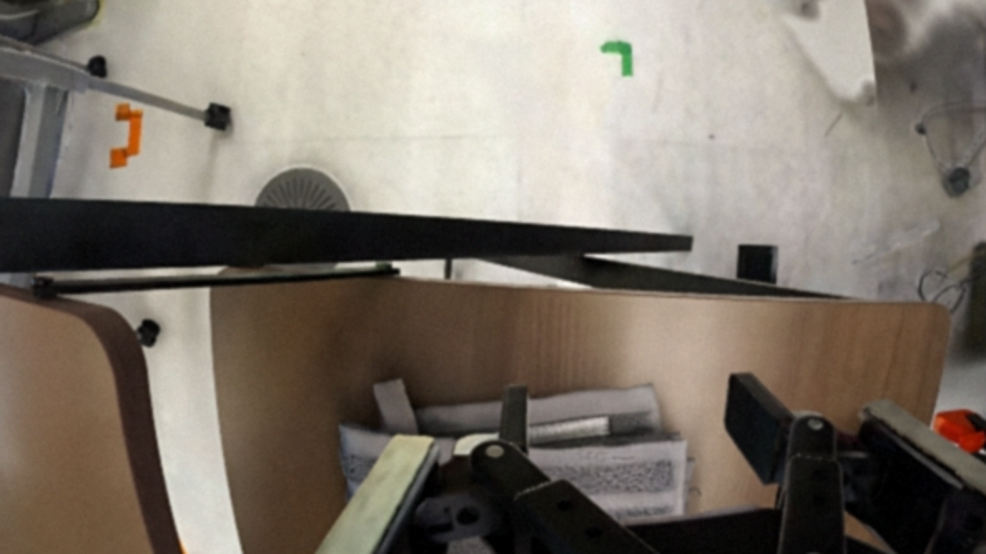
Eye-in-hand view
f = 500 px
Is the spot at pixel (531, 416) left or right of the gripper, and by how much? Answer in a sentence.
Compared with the fingertips, the spot at pixel (531, 416) sits off to the side by 0.033 m to the left.
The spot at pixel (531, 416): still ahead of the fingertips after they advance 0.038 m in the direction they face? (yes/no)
yes
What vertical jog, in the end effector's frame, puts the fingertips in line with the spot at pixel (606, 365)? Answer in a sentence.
The TCP, moving up or down in the gripper frame to center on the spot at pixel (606, 365), needs to go 0.019 m down.
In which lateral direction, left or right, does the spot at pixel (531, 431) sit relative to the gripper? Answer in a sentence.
In this image, the spot at pixel (531, 431) sits on the gripper's left.
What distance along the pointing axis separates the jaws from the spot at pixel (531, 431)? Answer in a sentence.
Ignoring sideways offset, the spot at pixel (531, 431) is ahead of the fingertips along the approach axis by 0.060 m.
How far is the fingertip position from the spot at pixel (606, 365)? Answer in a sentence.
The spot at pixel (606, 365) lies roughly 0.073 m from the fingertips.
